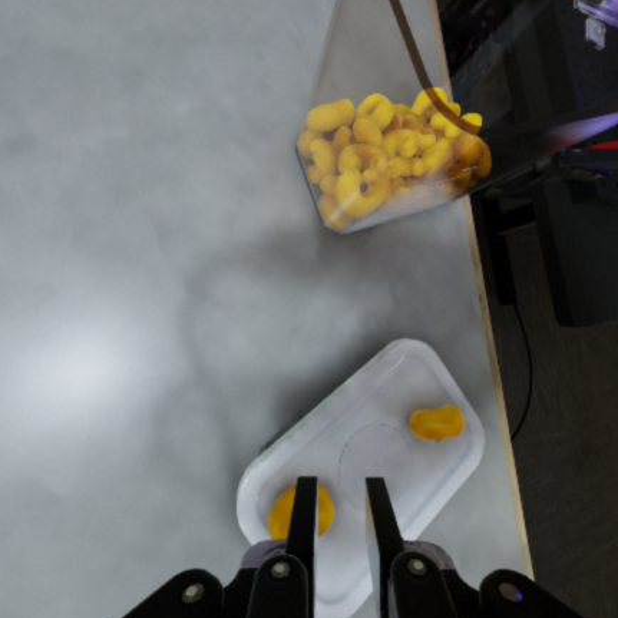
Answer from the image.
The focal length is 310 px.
Tell me the up/down offset of the clear container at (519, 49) relative to the end effector's line of sight in the wrist image.
245 mm up.
In the approach direction, what's the distance between the fingertips and the puff at (435, 426)?
76 mm.
For alignment with the spot at (244, 22), what lateral step should the arm take?
75 mm to the left.
How far off is the spot at (244, 22) from whoever took this picture?
254 mm.
